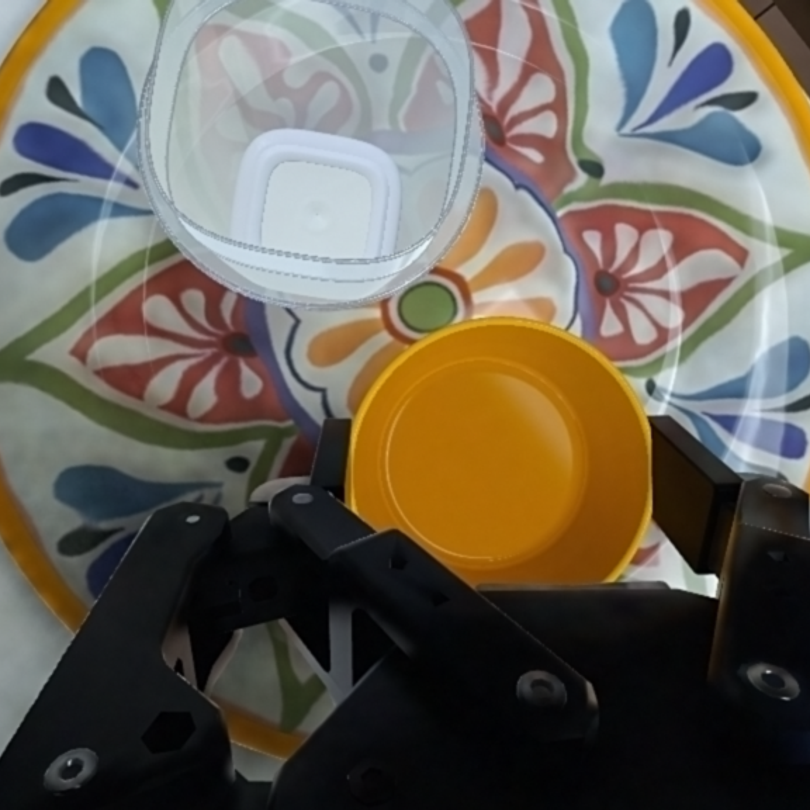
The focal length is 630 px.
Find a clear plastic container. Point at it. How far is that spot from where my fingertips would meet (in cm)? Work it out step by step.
Where the fingertips would meet: pixel (488, 437), depth ≈ 16.9 cm
Clear plastic container: pixel (404, 175), depth ≈ 18.3 cm
Forward = object depth - fingertip depth = 18.3 - 16.9 = 1.4 cm
Right of the fingertips ≈ -2.2 cm
Down from the fingertips ≈ -7.5 cm
Total distance = √(forward² + right² + down²) = √(1.4² + (-2.2)² + (-7.5)²) = 7.9 cm
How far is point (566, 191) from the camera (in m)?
0.195
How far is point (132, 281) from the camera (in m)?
0.178
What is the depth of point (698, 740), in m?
0.070
